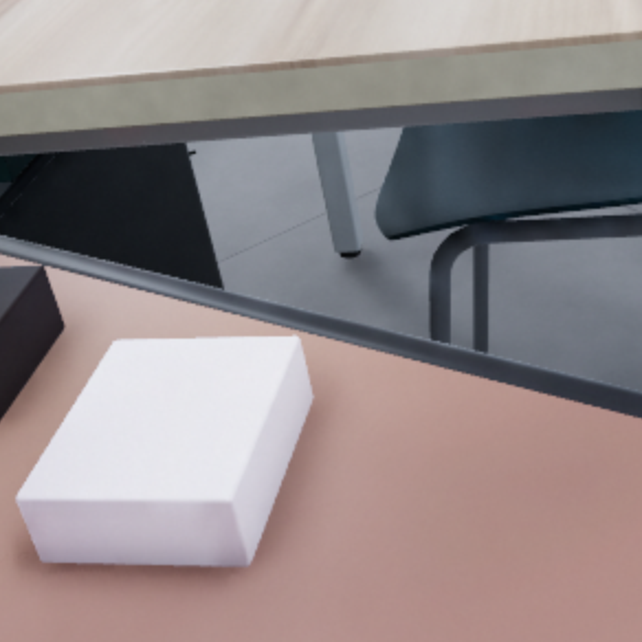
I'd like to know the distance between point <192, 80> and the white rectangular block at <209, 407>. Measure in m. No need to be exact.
0.31 metres
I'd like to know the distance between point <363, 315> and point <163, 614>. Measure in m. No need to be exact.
1.52 metres
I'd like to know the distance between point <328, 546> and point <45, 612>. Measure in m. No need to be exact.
0.06 metres
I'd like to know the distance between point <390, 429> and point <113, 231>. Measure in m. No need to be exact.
1.00 metres
